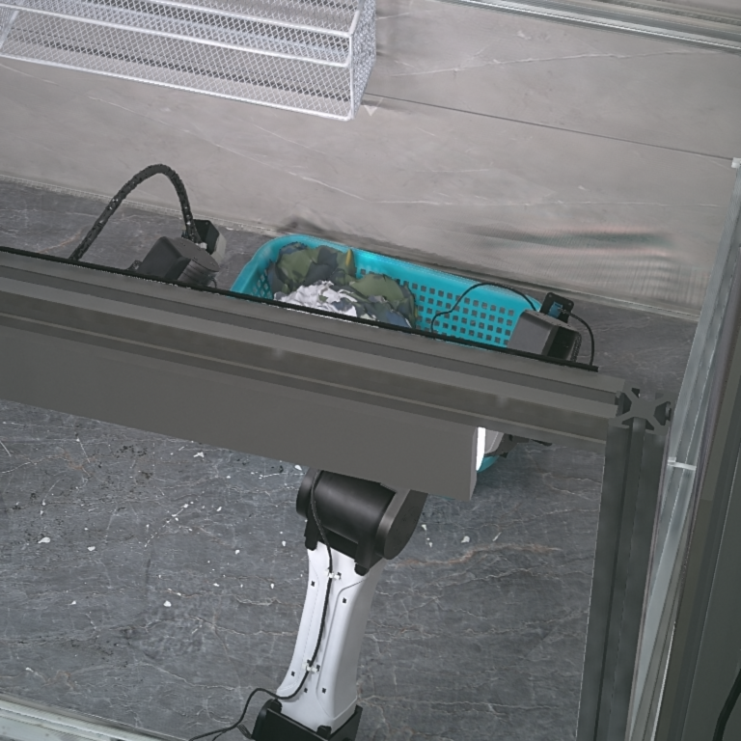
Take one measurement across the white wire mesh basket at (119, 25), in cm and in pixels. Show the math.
True size ≈ 40.5 cm
Edge pixels: (20, 60), (376, 60)
Apparent size = 376 − 20 = 356 px
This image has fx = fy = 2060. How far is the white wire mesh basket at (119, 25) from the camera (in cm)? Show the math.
Distance from the camera = focal length × true size ÷ apparent size = 2060 × 40.5 ÷ 356 = 234.4 cm
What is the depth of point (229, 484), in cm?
227.2
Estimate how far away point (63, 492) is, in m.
2.27
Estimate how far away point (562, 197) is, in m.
2.40
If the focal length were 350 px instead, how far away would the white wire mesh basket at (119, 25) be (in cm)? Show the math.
Distance from the camera = focal length × true size ÷ apparent size = 350 × 40.5 ÷ 356 = 39.8 cm
